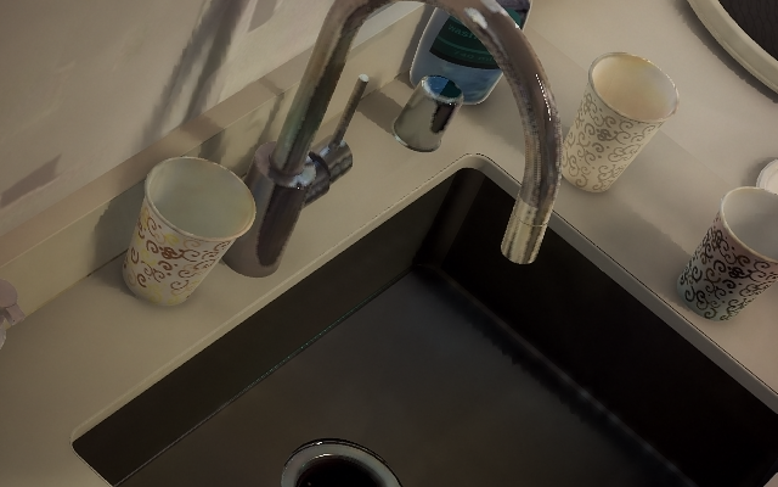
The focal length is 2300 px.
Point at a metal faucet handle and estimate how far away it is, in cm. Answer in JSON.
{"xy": [333, 150], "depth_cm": 197.4}
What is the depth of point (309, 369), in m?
2.130
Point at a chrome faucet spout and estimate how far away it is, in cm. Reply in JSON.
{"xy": [529, 84], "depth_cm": 168.3}
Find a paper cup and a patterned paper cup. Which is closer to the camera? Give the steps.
Paper cup: at (609, 100), depth ≈ 216.3 cm
Patterned paper cup: at (170, 218), depth ≈ 191.5 cm
Comparison: 191.5 < 216.3
Closer: patterned paper cup
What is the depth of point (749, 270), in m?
2.024
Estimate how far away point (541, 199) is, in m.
1.719
